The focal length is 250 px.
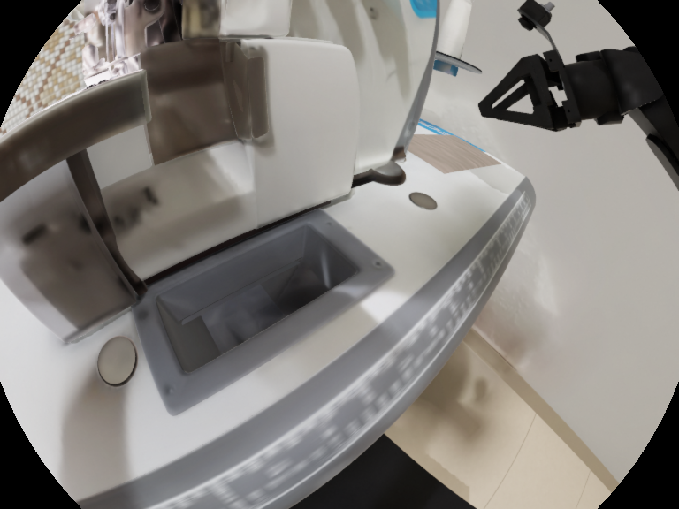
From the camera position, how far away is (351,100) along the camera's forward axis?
12.3cm

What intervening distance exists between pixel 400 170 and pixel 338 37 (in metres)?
0.134

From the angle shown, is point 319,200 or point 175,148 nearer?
point 175,148

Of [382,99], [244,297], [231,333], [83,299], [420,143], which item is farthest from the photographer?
[420,143]

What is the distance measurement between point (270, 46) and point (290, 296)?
19.3cm

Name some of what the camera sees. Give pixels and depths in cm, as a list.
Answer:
- grey scrap chute [352,264]: 14.2 cm
- sewing machine component [57,264]: 5.4 cm

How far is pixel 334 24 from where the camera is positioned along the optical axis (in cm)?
10.5

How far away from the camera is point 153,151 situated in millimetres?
81

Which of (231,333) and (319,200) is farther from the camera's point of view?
(231,333)

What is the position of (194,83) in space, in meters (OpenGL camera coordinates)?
(-0.066, 0.079, -0.082)

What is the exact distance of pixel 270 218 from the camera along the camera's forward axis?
0.467 feet

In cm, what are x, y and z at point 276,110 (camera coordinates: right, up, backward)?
(-2.9, 6.6, -9.9)

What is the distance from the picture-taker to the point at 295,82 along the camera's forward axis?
96mm

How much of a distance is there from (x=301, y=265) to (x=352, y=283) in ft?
0.226

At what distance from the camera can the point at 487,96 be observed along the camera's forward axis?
18.1 cm

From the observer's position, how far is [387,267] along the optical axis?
14.4 cm

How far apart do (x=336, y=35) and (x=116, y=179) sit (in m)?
0.144

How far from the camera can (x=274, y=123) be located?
4.03 inches
